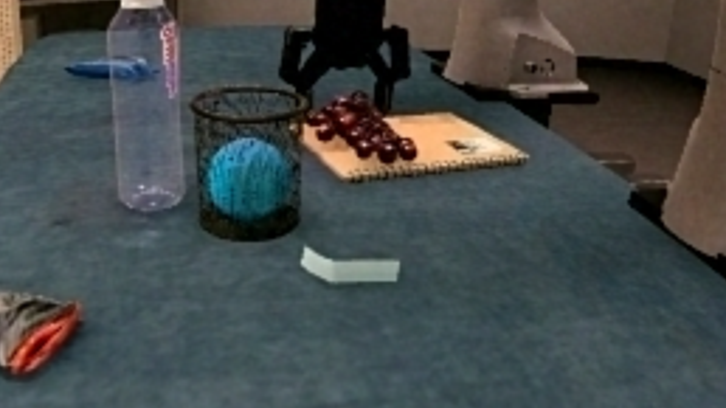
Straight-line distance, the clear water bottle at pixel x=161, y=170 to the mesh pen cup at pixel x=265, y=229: 99 mm.
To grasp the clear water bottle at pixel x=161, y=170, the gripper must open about 52 mm.
